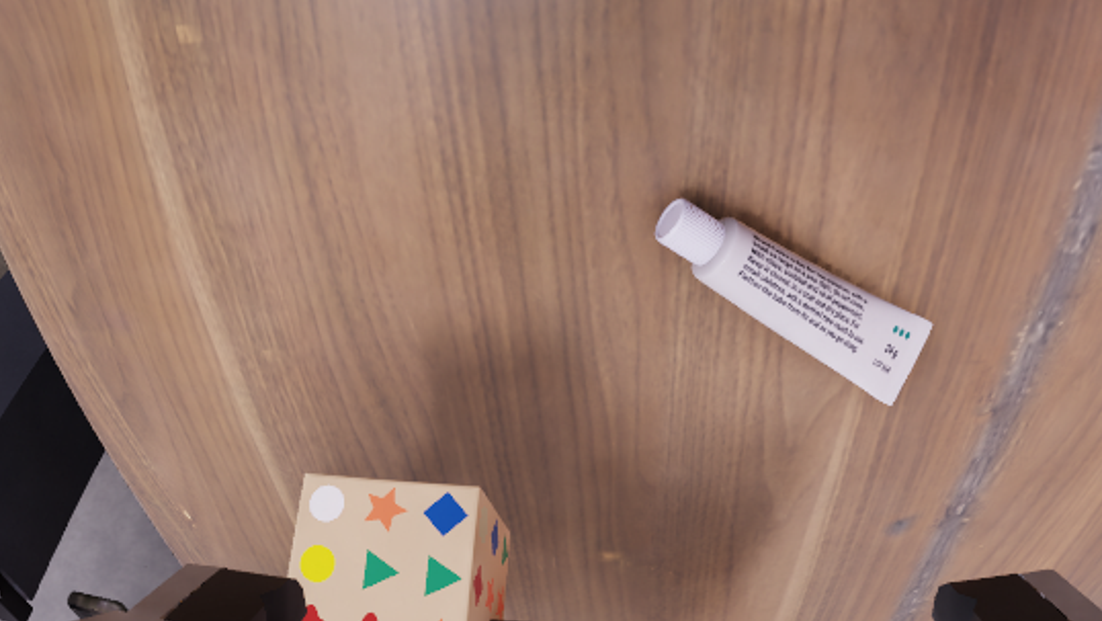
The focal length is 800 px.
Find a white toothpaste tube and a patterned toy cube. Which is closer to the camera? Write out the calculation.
White toothpaste tube: at (883, 363), depth ≈ 30.1 cm
Patterned toy cube: at (447, 544), depth ≈ 21.2 cm
Compare the depths: 21.2 < 30.1
Answer: patterned toy cube
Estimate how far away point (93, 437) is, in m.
0.640
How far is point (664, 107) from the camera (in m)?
0.252
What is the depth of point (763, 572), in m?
0.425
